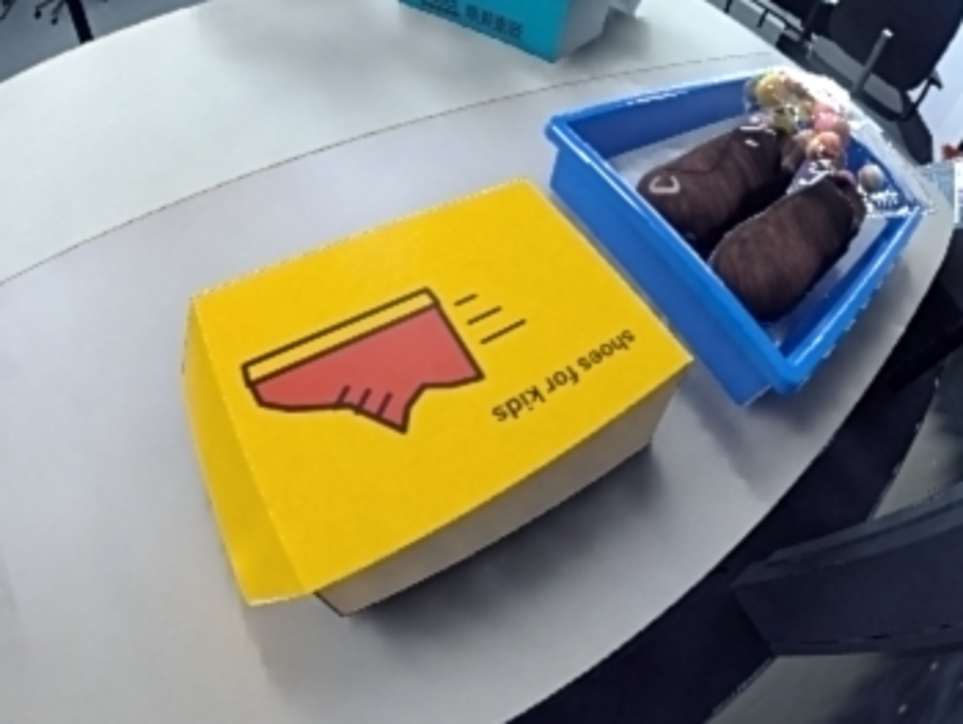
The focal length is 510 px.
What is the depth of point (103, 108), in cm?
42.2
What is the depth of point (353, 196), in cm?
36.7
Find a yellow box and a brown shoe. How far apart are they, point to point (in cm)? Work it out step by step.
Yellow box: pixel (524, 386), depth: about 20.6 cm
Brown shoe: pixel (755, 273), depth: about 27.5 cm
Offset in the image plane: about 16.9 cm
Depth offset = 27.5 - 20.6 = 6.9 cm
Distance = sqrt(offset in the image plane^2 + depth offset^2) = sqrt(16.9^2 + 6.9^2) = 18.3 cm
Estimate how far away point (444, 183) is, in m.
0.382
